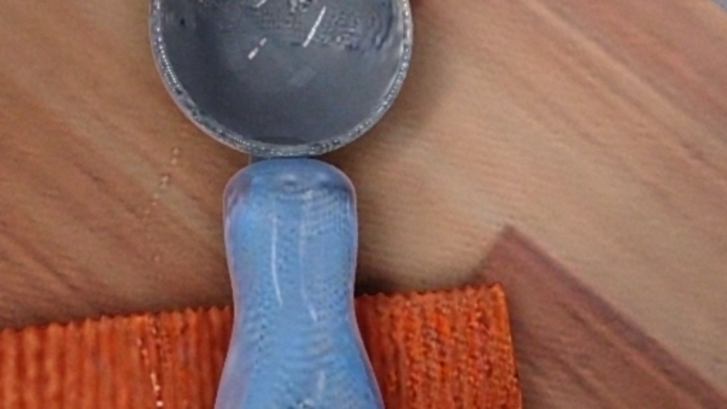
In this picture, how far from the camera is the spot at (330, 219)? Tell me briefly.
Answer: Estimated at 14.9 centimeters.
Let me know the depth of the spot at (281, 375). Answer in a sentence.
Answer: It's roughly 14.3 centimeters from the lens.
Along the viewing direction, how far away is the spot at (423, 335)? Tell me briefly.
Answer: Depth: 16.3 centimeters.
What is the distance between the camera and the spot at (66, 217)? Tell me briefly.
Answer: Estimated at 16.4 centimeters.
